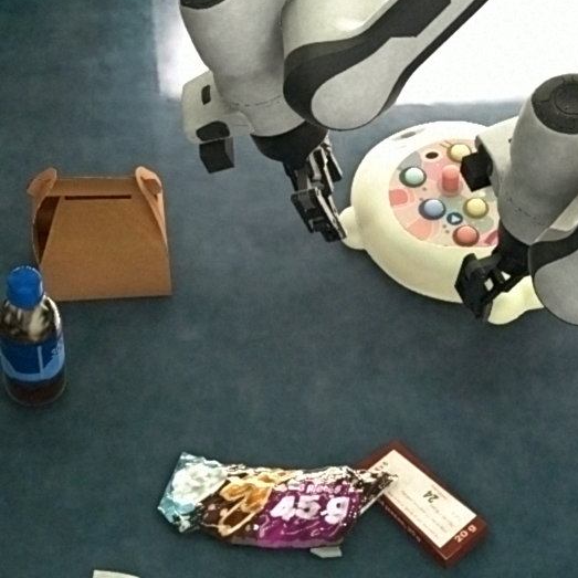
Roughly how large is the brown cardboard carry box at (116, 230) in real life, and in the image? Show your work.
True size ≈ 12.9 cm
Edge pixels: (32, 238), (165, 226)
Size in pixels = √((165 − 32)² + (238 − 226)²) = 134 px
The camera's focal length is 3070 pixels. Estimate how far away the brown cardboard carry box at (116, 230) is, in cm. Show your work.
Depth = focal length × true size ÷ size in pixels = 3070 × 12.9 ÷ 134 = 295.5 cm
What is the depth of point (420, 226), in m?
2.92
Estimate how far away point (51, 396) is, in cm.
282.0
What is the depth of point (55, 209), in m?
2.94
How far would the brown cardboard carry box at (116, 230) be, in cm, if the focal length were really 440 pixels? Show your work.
Depth = focal length × true size ÷ size in pixels = 440 × 12.9 ÷ 134 = 42.4 cm
